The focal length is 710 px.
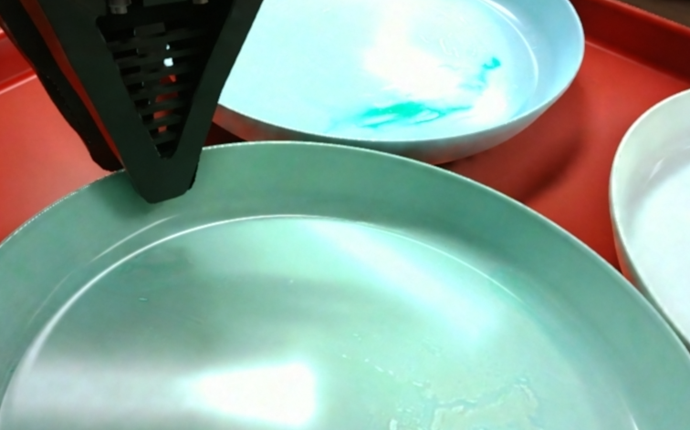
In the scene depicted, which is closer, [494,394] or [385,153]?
[494,394]

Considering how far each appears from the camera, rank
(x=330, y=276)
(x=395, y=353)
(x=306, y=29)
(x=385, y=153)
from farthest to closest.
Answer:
1. (x=306, y=29)
2. (x=385, y=153)
3. (x=330, y=276)
4. (x=395, y=353)

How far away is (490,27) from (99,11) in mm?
217

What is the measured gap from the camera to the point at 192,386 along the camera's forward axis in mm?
176

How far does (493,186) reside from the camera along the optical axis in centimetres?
26.2

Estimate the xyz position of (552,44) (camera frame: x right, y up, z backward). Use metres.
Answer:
(0.092, 0.075, -0.317)

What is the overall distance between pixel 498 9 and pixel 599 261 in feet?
0.582

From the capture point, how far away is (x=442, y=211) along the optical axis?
23.7 centimetres

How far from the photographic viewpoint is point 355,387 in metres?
0.184

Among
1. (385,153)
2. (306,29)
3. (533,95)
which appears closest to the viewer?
(385,153)

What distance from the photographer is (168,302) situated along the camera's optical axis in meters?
0.196

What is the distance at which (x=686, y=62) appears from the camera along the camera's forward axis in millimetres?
319

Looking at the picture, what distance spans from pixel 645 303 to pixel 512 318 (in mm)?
37

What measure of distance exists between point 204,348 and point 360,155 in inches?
3.40

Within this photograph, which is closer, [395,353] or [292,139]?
[395,353]

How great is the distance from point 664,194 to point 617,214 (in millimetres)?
50

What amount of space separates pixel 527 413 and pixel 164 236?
117 millimetres

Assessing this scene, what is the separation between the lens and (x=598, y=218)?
0.831 feet

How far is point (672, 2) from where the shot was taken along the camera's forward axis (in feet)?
1.244

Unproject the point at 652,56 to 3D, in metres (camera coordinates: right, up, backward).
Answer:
(0.139, 0.072, -0.326)

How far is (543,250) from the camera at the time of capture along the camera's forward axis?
0.730 ft

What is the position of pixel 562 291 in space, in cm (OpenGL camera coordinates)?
(6.6, -2.3, -21.8)

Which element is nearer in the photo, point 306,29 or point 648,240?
point 648,240
